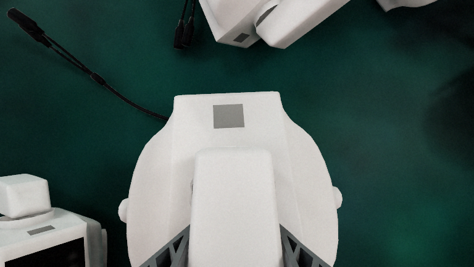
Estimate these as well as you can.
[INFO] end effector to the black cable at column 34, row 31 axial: 23.8 cm
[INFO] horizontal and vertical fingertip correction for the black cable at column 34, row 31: left by 22.7 cm, then up by 6.0 cm
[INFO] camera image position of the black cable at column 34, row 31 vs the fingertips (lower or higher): higher
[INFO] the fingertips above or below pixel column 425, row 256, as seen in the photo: above
